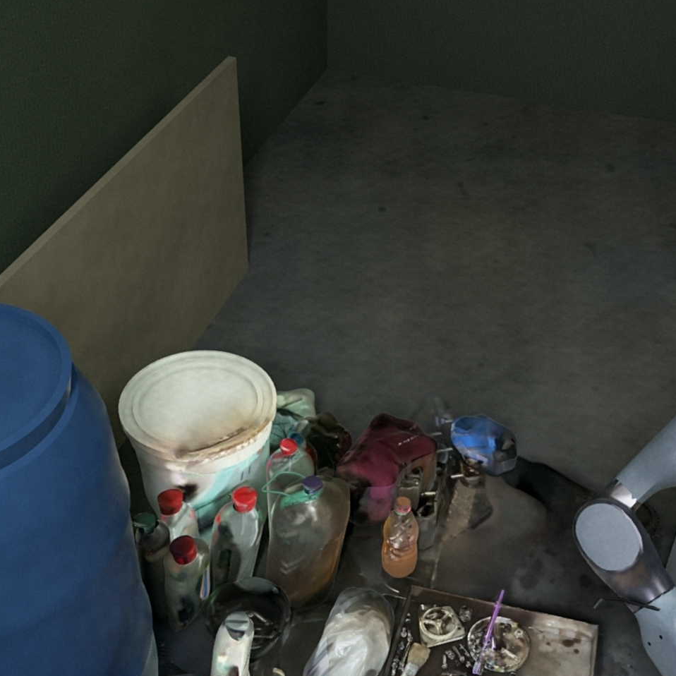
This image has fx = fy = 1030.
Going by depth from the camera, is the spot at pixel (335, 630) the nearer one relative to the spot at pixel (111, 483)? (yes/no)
No
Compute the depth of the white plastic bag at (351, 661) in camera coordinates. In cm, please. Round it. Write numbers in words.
One hundred seventy-five centimetres
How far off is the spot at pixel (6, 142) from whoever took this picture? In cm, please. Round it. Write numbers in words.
Two hundred seven centimetres
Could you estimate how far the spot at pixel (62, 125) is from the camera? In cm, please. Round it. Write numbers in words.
Two hundred twenty-five centimetres
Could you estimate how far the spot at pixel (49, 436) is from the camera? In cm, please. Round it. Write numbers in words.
One hundred thirty-two centimetres
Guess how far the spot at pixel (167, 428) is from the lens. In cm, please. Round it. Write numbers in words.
One hundred ninety-three centimetres
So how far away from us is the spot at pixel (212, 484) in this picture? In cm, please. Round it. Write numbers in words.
One hundred ninety-three centimetres
